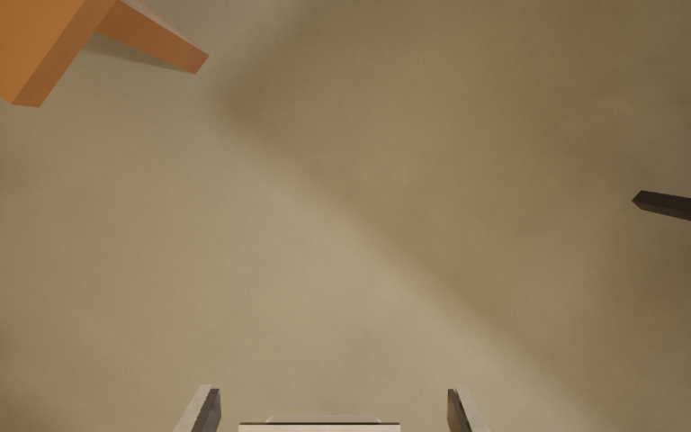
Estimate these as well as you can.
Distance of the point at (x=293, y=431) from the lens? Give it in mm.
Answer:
86
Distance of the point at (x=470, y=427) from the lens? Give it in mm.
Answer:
164
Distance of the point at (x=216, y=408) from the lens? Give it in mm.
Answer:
181
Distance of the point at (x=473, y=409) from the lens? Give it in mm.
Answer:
172
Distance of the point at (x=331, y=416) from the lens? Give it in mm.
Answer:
101
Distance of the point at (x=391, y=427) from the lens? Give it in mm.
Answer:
86
